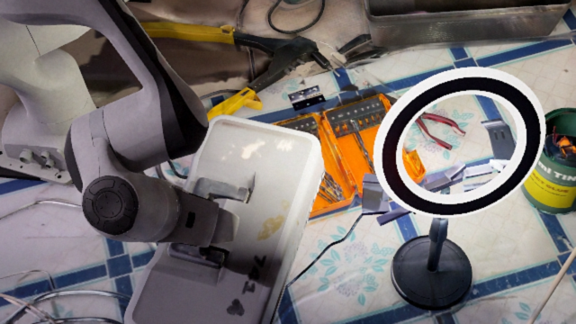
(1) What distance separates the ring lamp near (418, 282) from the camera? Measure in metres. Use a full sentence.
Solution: The picture puts the ring lamp near (418, 282) at a depth of 1.39 m.
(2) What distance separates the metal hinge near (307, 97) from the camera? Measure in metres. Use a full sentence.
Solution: The picture puts the metal hinge near (307, 97) at a depth of 1.63 m.
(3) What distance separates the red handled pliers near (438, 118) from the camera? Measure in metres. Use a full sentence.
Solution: The picture puts the red handled pliers near (438, 118) at a depth of 1.58 m.
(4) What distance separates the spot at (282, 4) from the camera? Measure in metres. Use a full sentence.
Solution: The picture puts the spot at (282, 4) at a depth of 1.78 m.
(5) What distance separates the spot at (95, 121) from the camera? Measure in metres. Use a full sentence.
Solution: The picture puts the spot at (95, 121) at a depth of 1.04 m.
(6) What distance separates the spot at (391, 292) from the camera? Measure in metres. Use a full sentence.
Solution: The picture puts the spot at (391, 292) at a depth of 1.41 m.
